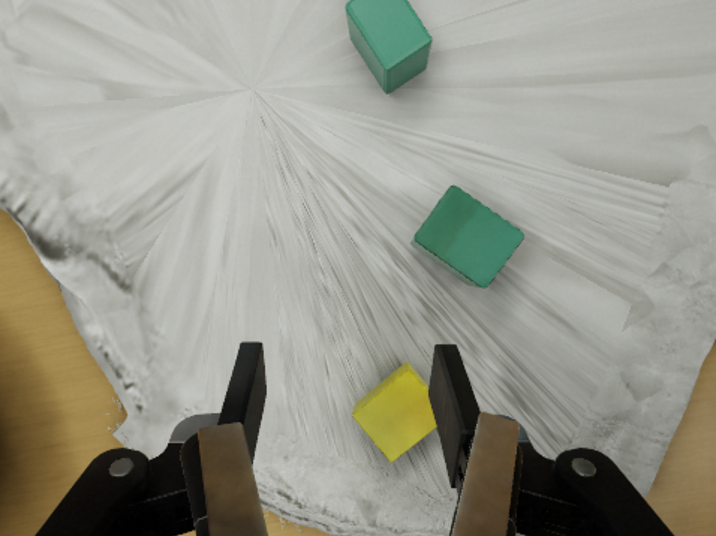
Prompt: How big is the gap between the gripper tips and the yellow block at <403, 410> in centimetres? Number only.
Response: 8.4

Prompt: What's the forward offset of the green block at <462, 229> from the fingertips along the tool axis in centimetres? Number only.
Response: 6.4

Prompt: Would you say the green block at <462, 229> is left or right of the gripper?
Response: right

Prompt: What is the remaining forward travel for the fingers to reach the spot at <614, 180> in centimetres? Number only.
Response: 10.6

Prompt: What vertical correction in the tool frame aligns the tool tip with the green block at <462, 229> in centimetres? Number only. Use signs: + is up.
Response: +1.9

Prompt: What is the depth gap between the gripper fingertips and the spot at <575, 307>, along the approach direction only in centimetres? Number only.
Response: 7.8

